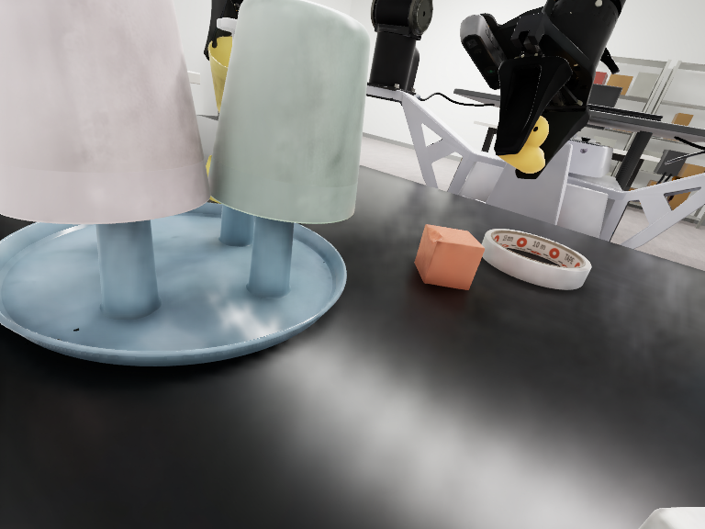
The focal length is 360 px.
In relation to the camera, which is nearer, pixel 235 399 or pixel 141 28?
pixel 141 28

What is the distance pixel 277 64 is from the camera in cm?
13.7

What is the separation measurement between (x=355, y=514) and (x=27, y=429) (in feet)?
0.346

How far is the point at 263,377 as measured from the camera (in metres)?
0.150

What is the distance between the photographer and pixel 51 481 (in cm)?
10.1

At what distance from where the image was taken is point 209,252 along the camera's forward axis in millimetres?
235

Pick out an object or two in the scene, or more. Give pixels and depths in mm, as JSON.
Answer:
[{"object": "green cup", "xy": [295, 106], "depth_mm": 142}, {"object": "white tape roll", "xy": [532, 273], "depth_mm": 288}, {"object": "yellow toy duck", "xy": [531, 150], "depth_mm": 304}, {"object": "orange block", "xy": [442, 254], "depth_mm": 247}]

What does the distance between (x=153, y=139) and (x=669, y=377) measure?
0.928ft

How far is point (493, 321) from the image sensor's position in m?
0.226

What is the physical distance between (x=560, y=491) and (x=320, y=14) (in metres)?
0.193

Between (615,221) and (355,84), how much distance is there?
666 mm

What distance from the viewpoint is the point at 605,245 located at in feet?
1.459

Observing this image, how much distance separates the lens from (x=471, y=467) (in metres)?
0.129

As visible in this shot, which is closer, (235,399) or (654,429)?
(235,399)

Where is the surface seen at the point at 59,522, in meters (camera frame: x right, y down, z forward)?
(-0.076, 0.066, 0.093)

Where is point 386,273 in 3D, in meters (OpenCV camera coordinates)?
(0.024, 0.006, 0.261)

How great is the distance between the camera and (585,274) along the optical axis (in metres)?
0.293
